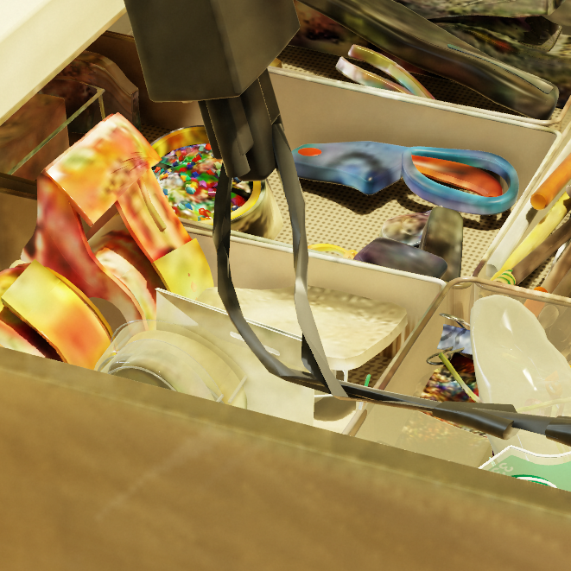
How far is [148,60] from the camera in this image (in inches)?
17.86

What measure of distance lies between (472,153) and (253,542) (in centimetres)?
39.5

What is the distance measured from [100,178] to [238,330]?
0.431 meters

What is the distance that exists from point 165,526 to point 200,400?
5.2 centimetres

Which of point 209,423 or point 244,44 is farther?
point 209,423

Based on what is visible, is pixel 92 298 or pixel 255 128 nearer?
pixel 255 128

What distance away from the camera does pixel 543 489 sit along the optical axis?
66.6 centimetres

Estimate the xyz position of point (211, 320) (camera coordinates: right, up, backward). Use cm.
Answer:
(-3.0, -1.4, -85.3)

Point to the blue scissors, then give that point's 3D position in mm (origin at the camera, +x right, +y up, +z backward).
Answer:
[384,159], at (50, 63, -1059)

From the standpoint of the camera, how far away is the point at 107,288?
0.920 metres

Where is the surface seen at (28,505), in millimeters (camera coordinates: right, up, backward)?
(-92, -79, -751)

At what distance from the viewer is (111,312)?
0.980m

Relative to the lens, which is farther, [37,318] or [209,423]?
[37,318]

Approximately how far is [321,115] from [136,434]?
16.27 inches

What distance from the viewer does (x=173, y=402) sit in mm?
705

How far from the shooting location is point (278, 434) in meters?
0.690

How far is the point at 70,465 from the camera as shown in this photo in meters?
0.732

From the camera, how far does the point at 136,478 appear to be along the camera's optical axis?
2.368 ft
